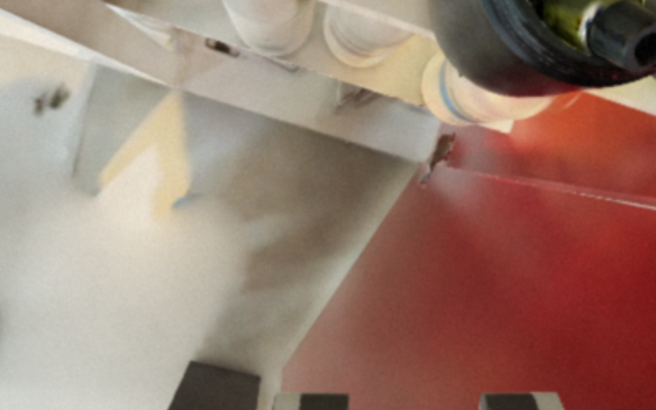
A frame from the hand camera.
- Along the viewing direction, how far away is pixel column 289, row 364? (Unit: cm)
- About 108.0 centimeters
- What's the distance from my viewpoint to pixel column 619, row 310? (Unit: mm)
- About 339 millimeters
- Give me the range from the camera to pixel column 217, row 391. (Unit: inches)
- About 41.8 inches
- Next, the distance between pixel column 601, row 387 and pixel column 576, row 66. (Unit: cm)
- About 18.0 centimeters
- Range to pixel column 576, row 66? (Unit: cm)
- About 23.9 centimeters
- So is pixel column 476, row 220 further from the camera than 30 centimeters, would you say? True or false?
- True
